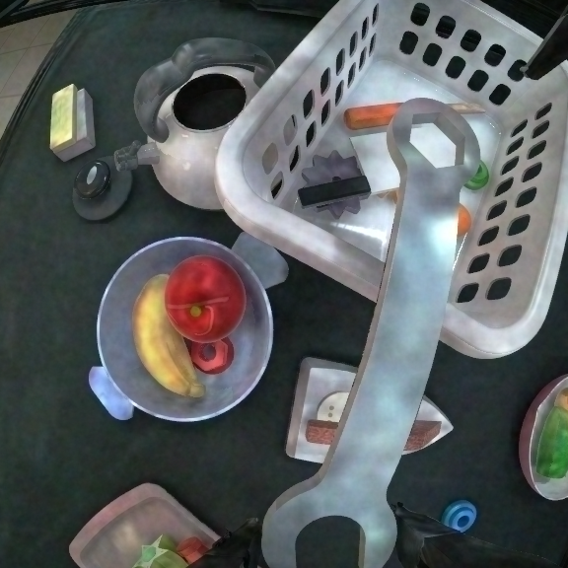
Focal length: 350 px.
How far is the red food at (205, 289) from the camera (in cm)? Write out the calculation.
True size ≈ 5.6 cm
Edges: (205, 255), (205, 342)
Size in the image = 342 - 255 = 87 px
Depth = focal length · true size / size in the image = 350 · 5.6 / 87 = 22.5 cm
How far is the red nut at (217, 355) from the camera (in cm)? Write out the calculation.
True size ≈ 3.3 cm
Edges: (191, 359), (234, 353)
Size in the image = √((234 - 191)² + (359 - 353)²) = 43 px
Depth = focal length · true size / size in the image = 350 · 3.3 / 43 = 26.9 cm
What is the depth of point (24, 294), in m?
0.268
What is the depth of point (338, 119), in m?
0.284
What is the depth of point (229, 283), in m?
0.214
